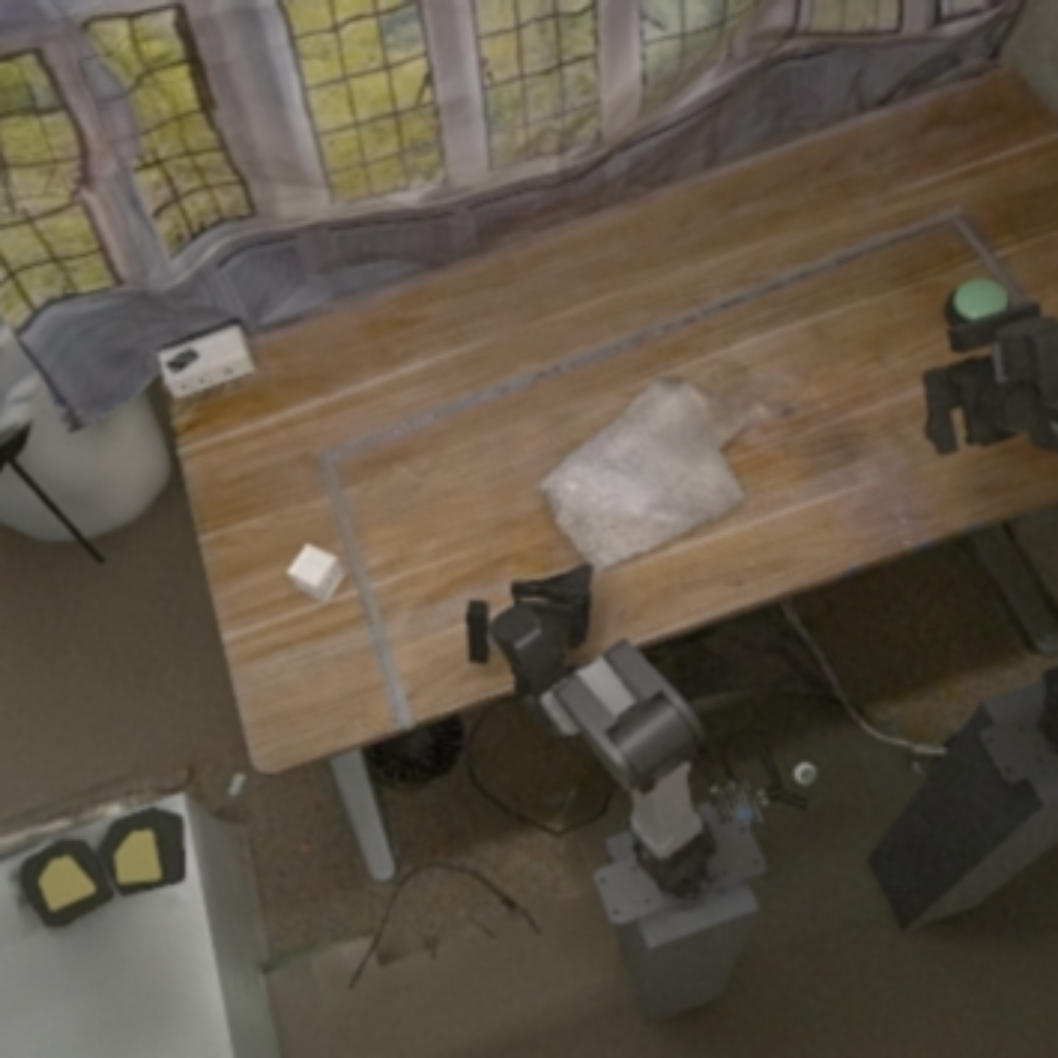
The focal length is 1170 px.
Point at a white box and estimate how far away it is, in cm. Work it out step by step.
Location: (183, 369)
Edges: (164, 376), (247, 348)
Span in the image = √((247 - 164)² + (376 - 348)²) = 88 px
Actual span ≈ 14.0 cm
Depth = focal length × actual span / span in the image = 1170 × 14.0 / 88 = 186.1 cm
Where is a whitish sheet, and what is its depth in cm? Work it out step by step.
Location: (661, 449)
Edges: (575, 546), (737, 406)
Span in the image = √((737 - 575)² + (546 - 406)²) = 214 px
Actual span ≈ 32.3 cm
Depth = focal length × actual span / span in the image = 1170 × 32.3 / 214 = 176.6 cm
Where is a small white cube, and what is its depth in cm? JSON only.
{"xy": [315, 581], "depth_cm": 165.1}
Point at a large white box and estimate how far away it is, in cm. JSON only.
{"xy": [85, 942], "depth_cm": 211.2}
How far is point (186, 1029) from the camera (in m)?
2.011
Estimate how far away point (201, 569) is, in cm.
278.7
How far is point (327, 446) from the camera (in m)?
1.814
